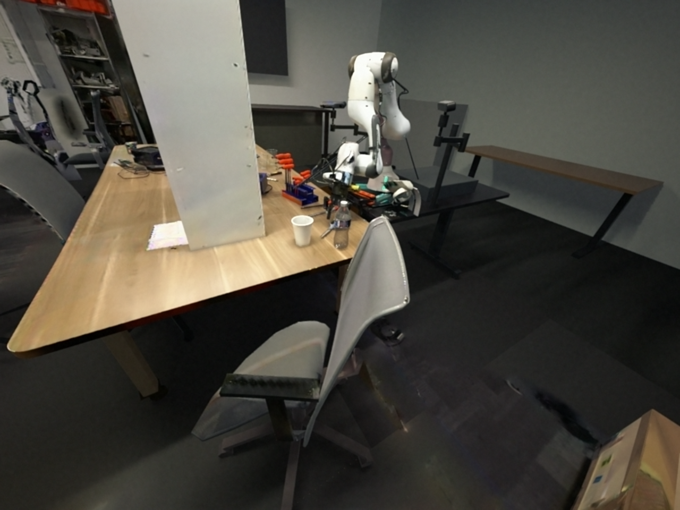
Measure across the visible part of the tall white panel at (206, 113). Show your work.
Actual span ≈ 29.9 cm
Edge pixels: (151, 125), (250, 105)
Span in the image = √((250 − 151)² + (125 − 105)²) = 101 px
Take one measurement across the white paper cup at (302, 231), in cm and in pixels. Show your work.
Actual span ≈ 13.0 cm
Edge pixels: (302, 215), (302, 246)
Span in the image = 246 − 215 = 31 px
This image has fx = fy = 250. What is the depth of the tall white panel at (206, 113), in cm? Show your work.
Distance = focal length × actual span / span in the image = 250 × 29.9 / 101 = 74.0 cm
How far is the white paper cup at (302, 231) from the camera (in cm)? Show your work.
Distance = focal length × actual span / span in the image = 250 × 13.0 / 31 = 104.8 cm
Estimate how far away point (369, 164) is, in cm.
110.8
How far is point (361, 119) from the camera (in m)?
1.055
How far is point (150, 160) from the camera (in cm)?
179.5
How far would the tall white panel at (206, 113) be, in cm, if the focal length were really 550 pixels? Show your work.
Distance = focal length × actual span / span in the image = 550 × 29.9 / 101 = 162.8 cm
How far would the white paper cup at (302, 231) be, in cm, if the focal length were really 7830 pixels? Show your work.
Distance = focal length × actual span / span in the image = 7830 × 13.0 / 31 = 3283.5 cm
